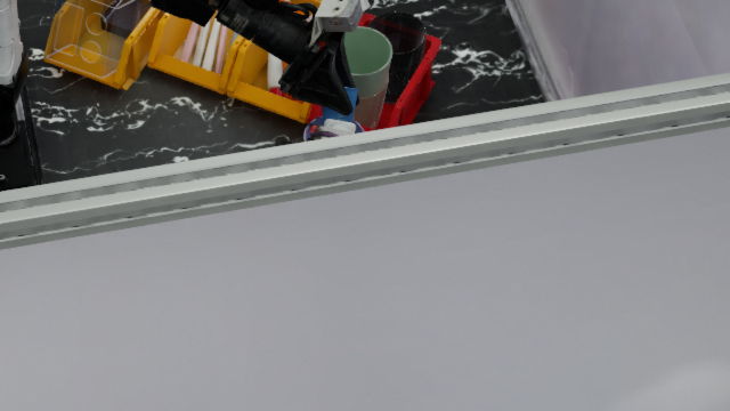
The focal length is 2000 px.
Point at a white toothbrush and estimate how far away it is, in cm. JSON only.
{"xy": [211, 42], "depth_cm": 278.7}
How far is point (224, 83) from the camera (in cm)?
273.1
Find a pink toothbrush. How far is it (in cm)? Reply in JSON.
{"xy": [187, 50], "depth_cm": 279.7}
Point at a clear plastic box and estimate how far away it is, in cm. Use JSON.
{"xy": [103, 32], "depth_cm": 276.5}
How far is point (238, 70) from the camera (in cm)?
272.3
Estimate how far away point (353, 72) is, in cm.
271.5
